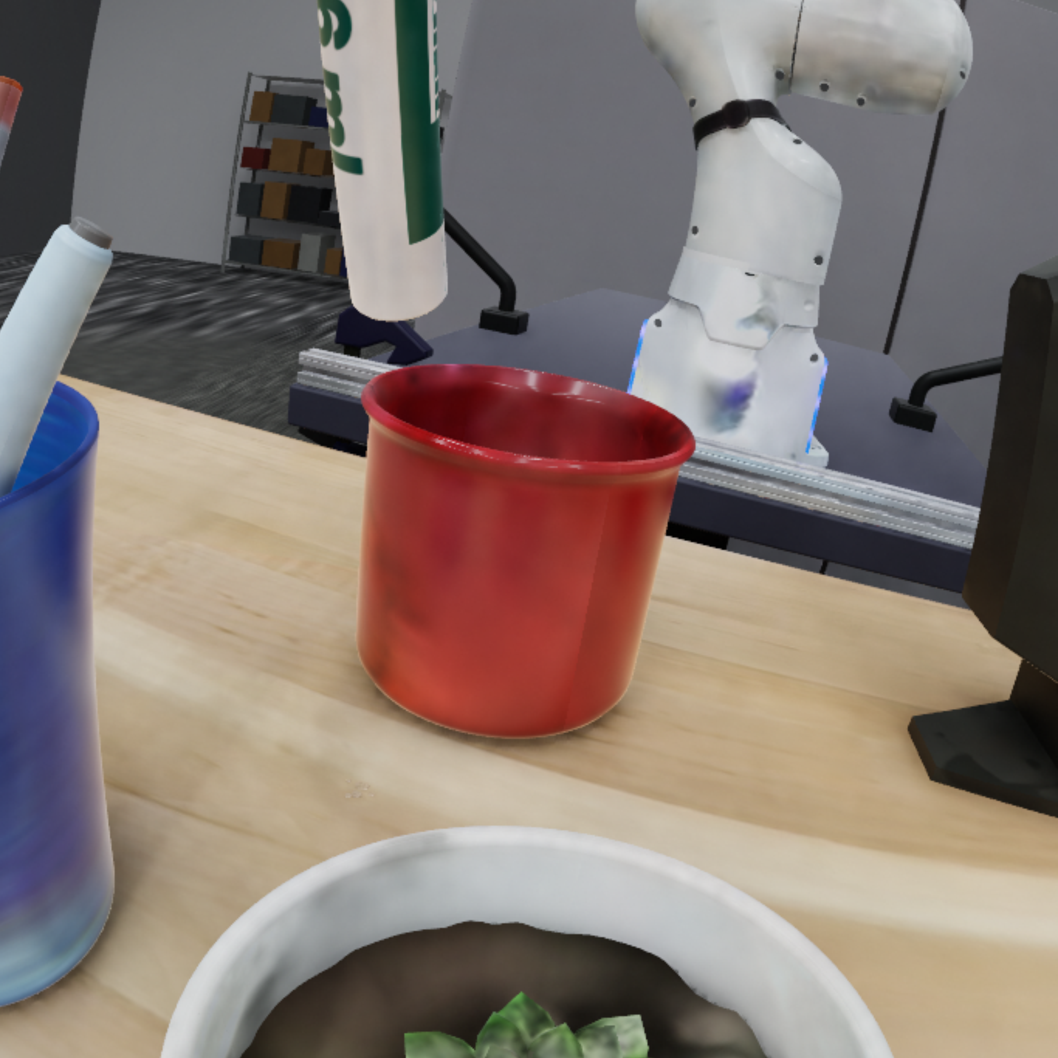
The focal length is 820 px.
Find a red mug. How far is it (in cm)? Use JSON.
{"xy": [515, 515], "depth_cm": 17.9}
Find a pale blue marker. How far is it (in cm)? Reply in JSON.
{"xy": [72, 257], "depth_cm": 7.2}
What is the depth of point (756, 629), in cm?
29.1
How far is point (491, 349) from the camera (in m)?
0.874
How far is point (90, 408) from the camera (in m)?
0.108
